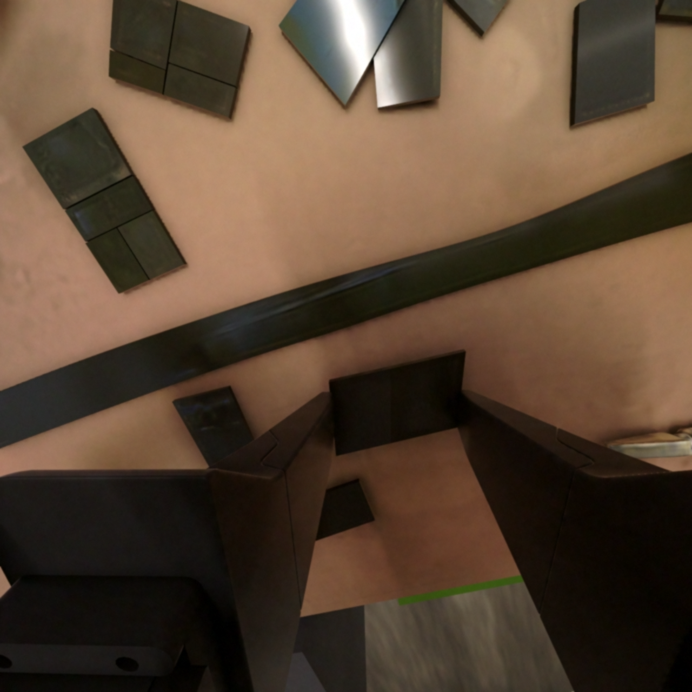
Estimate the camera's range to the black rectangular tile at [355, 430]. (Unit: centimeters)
It's 10.8 cm away.
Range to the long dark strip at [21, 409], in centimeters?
That's 13.7 cm.
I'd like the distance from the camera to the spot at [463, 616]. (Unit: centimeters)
It's roughly 133.2 cm from the lens.
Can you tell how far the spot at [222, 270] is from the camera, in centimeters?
11.8 cm.
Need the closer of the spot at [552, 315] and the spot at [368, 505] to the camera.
The spot at [552, 315], I think.
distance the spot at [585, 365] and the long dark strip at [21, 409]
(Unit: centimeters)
roughly 24.0 cm
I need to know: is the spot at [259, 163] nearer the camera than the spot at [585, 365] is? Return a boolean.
true
